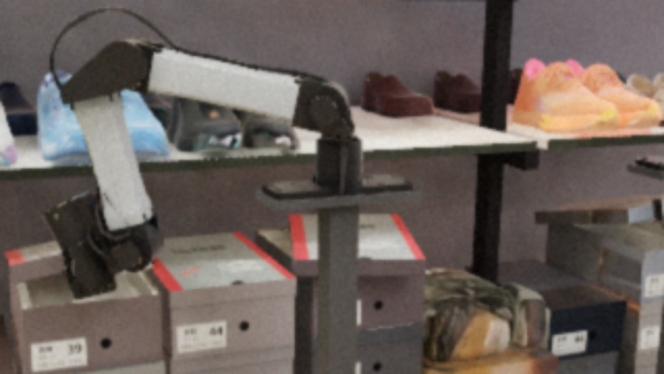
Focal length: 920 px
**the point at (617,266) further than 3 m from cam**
No

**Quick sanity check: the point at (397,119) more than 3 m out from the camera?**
No

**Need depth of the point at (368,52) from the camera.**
2.3 m

